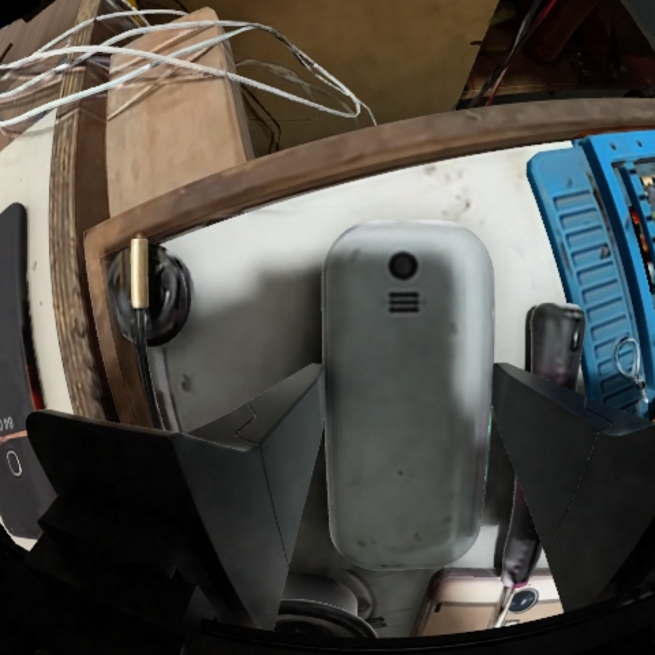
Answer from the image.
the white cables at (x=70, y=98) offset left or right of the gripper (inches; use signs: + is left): 5.7
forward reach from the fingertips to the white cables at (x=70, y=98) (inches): 1.4
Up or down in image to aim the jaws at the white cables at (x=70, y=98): up
